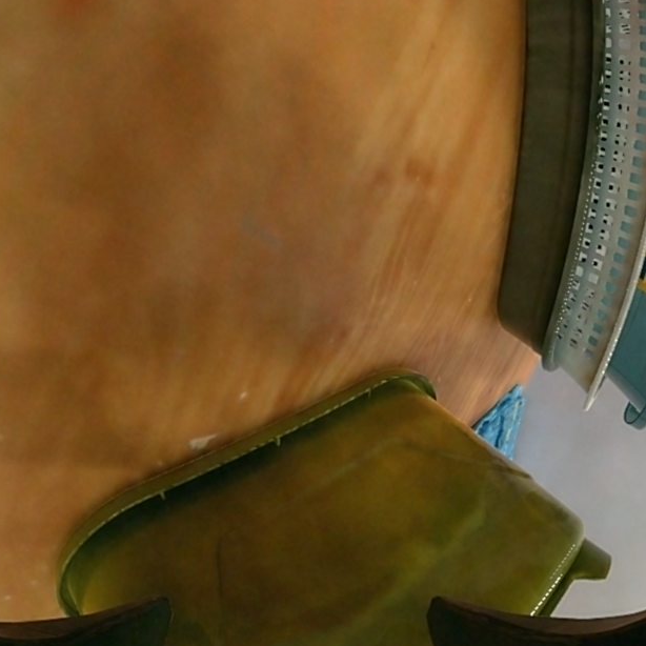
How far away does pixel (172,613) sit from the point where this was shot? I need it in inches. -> 3.9 in
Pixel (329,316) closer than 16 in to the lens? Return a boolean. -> True
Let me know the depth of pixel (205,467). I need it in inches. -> 6.2 in
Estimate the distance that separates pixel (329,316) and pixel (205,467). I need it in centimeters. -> 8.9 cm
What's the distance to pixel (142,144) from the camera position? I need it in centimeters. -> 10.2 cm
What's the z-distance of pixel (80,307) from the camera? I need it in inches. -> 4.3 in
